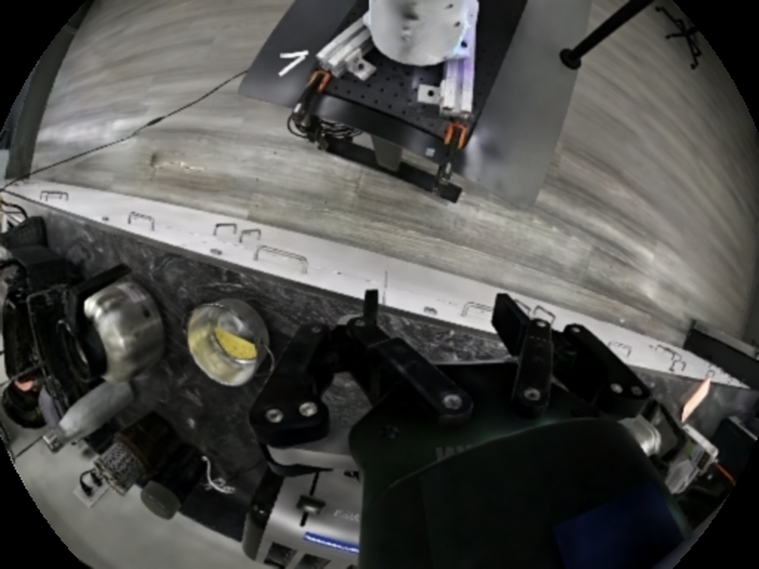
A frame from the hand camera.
The straight-line distance between the gripper tips and the silver coffee pot at (126, 328) is 43.8 cm.
The approach depth from the fingertips to the silver pot at (224, 314) is about 16.9 cm.
From the wrist cam's viewpoint, getting the tool on the silver pot at (224, 314) means going down.
